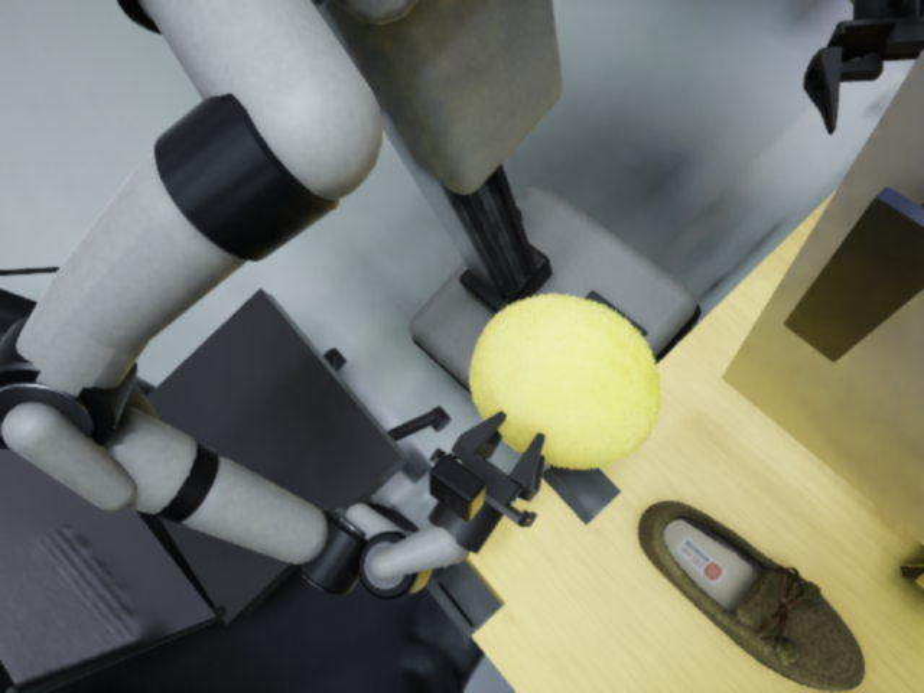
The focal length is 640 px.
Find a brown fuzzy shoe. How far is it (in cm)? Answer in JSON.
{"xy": [728, 594], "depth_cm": 67.6}
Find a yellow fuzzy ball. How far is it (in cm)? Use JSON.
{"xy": [585, 387], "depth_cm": 55.4}
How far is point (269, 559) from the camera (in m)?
1.13
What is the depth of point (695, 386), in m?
0.76
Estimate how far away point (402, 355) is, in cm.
166.3
